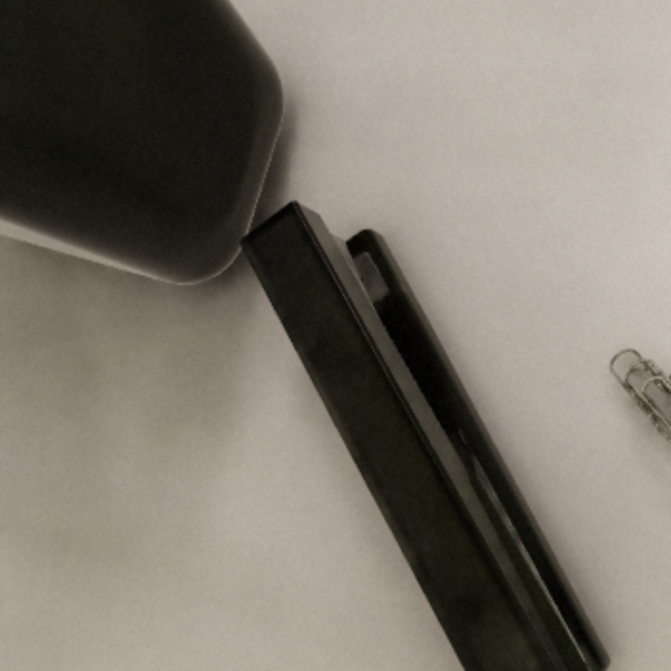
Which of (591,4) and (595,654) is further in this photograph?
(591,4)

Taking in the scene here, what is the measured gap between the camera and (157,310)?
0.31 metres

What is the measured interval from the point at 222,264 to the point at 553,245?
12.5cm

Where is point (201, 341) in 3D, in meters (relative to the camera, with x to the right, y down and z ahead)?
(-0.055, 0.003, 0.300)

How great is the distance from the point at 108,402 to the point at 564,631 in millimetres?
213

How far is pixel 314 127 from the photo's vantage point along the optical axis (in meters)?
0.30

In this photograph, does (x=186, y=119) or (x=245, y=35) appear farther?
(x=245, y=35)

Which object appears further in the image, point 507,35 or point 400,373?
point 507,35

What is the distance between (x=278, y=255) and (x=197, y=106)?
0.06m

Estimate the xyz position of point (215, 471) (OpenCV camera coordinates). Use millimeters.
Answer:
(-48, 55, 285)

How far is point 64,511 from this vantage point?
0.32m

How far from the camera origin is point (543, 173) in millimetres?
249

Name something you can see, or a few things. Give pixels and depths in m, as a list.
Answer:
- black stapler (457, 532): 0.190 m

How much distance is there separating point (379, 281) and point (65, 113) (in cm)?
11.0

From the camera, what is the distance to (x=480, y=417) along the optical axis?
23.9cm

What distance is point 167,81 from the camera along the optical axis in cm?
23.1

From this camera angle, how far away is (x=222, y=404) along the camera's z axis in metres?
0.29

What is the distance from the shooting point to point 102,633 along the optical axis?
0.962 feet
